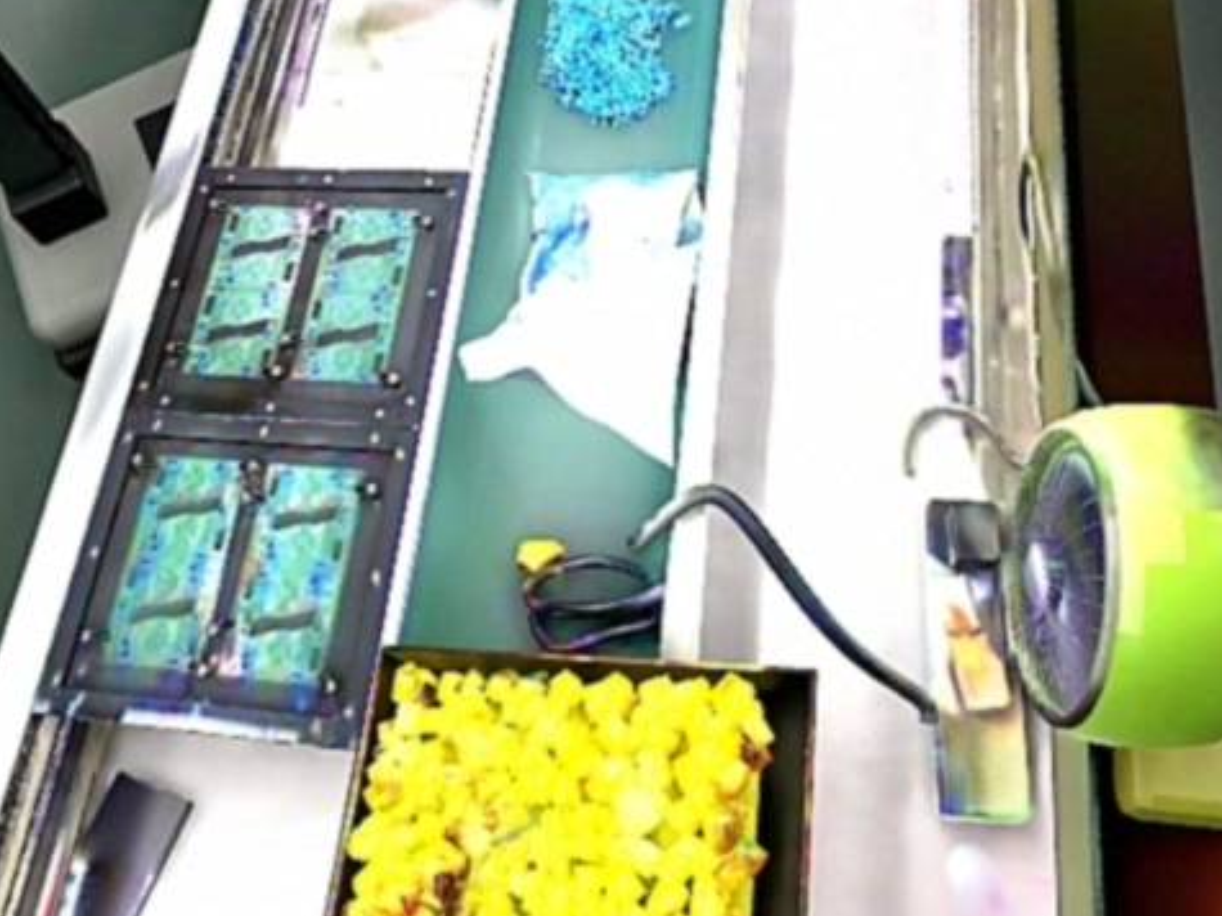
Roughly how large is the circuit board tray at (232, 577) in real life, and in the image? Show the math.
Physical size ≈ 25.9 cm
Edge pixels: (194, 733), (255, 419)
Apparent size = sqrt((255 - 194)^2 + (733 - 419)^2) = 320 px
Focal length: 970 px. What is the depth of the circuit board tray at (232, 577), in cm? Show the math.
Depth = focal length * physical size / apparent size = 970 * 25.9 / 320 = 78.5 cm
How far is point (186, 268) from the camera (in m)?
0.875
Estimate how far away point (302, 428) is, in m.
0.801
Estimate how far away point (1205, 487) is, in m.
0.455
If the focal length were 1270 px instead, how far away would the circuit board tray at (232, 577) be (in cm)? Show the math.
Depth = focal length * physical size / apparent size = 1270 * 25.9 / 320 = 102.8 cm
